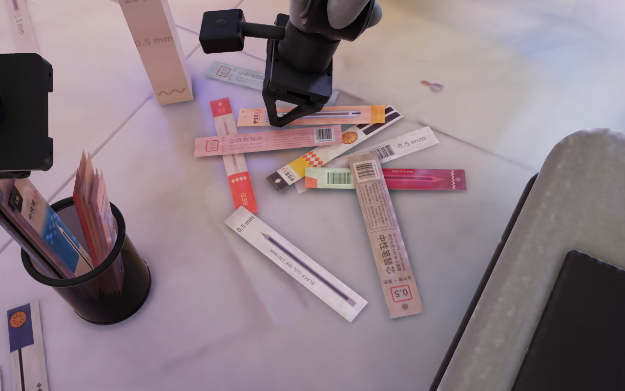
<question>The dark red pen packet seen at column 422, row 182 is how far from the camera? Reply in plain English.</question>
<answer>I'd estimate 66.0 centimetres.</answer>
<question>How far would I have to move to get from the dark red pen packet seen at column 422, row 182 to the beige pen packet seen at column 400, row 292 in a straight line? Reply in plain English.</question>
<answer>13.1 centimetres or so.</answer>
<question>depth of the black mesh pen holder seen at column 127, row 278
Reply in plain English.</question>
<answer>About 56.2 centimetres from the camera.</answer>
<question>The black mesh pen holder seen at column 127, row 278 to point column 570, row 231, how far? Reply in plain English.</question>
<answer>Approximately 38.0 centimetres.</answer>
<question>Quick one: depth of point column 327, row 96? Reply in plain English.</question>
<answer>Estimated at 62.4 centimetres.</answer>
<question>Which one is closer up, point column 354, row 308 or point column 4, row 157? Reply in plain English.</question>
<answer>Point column 4, row 157 is nearer the lens.</answer>
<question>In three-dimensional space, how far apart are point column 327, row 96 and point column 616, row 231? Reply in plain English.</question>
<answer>I'd say 31.4 centimetres.</answer>
